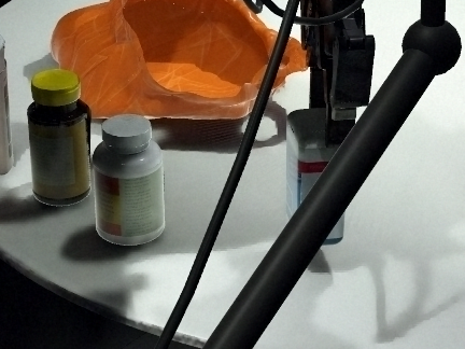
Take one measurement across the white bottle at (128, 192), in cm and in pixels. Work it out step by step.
Actual size ≈ 5.5 cm
Opposite edges: (94, 194), (163, 191)
Size in pixels = √((163 − 94)² + (194 − 191)²) = 69 px
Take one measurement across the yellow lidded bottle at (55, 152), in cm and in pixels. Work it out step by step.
Actual size ≈ 5.0 cm
Opposite edges: (30, 154), (90, 151)
Size in pixels = √((90 − 30)² + (154 − 151)²) = 60 px
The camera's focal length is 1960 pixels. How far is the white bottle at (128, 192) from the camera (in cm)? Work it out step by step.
Depth = focal length × actual size ÷ size in pixels = 1960 × 5.5 ÷ 69 = 156.2 cm
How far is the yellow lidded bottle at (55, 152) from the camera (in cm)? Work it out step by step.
Depth = focal length × actual size ÷ size in pixels = 1960 × 5.0 ÷ 60 = 163.3 cm
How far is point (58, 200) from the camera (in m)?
1.628
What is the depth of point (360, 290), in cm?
150.2
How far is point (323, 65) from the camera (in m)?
1.439
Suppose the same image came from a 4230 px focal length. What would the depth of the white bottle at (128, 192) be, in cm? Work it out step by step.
Depth = focal length × actual size ÷ size in pixels = 4230 × 5.5 ÷ 69 = 337.2 cm
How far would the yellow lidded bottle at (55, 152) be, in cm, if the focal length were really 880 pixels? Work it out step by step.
Depth = focal length × actual size ÷ size in pixels = 880 × 5.0 ÷ 60 = 73.3 cm
